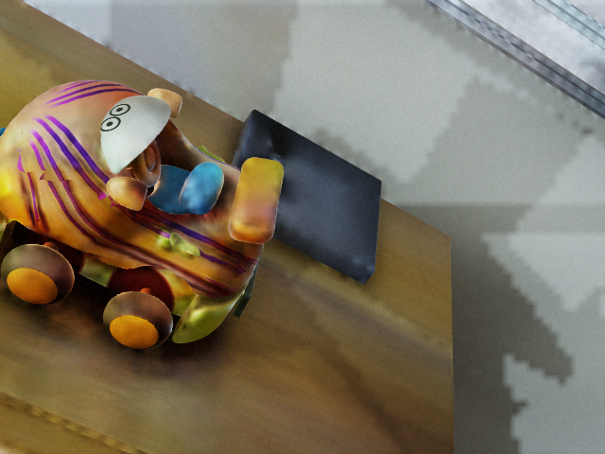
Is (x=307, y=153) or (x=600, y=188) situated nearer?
(x=307, y=153)

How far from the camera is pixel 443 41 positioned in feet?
1.650

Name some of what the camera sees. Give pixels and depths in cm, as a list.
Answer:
- orange toy car (115, 206): 34.0 cm

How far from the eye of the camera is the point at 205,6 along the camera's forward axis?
507 millimetres

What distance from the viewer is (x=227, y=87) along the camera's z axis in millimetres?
545

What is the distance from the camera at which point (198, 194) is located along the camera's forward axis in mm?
363

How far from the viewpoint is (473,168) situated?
0.564 meters

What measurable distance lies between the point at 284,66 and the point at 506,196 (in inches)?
6.88

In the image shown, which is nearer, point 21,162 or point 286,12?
point 21,162

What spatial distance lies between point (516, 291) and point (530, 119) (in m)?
0.156

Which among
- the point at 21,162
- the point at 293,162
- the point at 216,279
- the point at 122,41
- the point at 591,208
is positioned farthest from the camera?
the point at 591,208

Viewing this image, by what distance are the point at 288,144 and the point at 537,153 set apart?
16.7 cm

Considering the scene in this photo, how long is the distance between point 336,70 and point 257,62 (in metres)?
0.049

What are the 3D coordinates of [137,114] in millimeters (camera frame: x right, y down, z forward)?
(-69, -47, 358)

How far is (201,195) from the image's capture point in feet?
1.191

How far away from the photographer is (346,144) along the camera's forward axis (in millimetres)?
563

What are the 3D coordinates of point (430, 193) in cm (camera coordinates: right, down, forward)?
(8.7, -2.3, 58.2)

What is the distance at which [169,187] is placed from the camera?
37.4 centimetres
